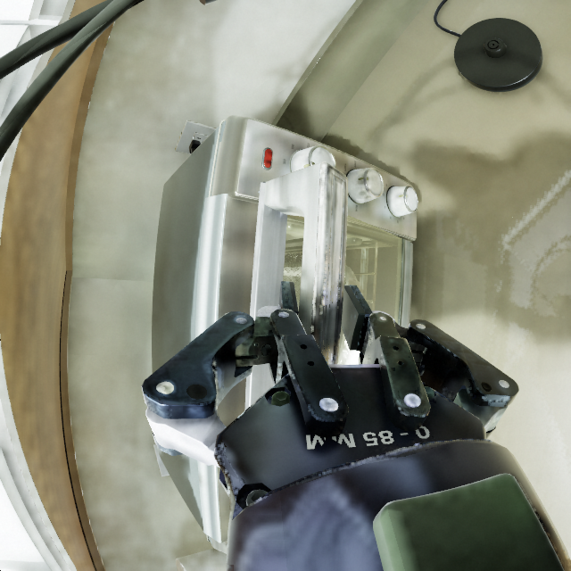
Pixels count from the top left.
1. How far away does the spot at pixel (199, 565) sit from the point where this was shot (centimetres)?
27.3 centimetres
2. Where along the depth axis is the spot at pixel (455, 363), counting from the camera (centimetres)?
10.3 centimetres
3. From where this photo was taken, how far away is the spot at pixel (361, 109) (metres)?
0.454 metres
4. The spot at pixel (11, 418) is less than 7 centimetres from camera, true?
nope
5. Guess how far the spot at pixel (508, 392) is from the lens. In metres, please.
0.082 metres
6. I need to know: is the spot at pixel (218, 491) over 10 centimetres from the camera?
yep
